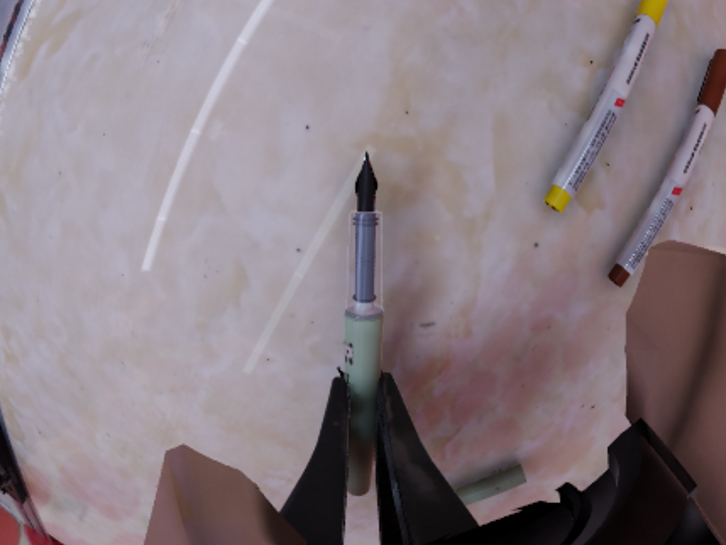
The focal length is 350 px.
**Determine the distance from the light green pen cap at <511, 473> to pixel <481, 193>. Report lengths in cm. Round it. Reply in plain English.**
The distance is about 16 cm.

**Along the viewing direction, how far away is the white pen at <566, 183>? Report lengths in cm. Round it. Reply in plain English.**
Close to 11 cm.

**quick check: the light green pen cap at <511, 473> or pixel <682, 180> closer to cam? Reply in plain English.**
Pixel <682, 180>.

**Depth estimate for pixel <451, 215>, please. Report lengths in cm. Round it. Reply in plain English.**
I'd estimate 12 cm.

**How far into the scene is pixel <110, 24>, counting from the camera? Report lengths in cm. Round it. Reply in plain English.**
I'd estimate 9 cm.

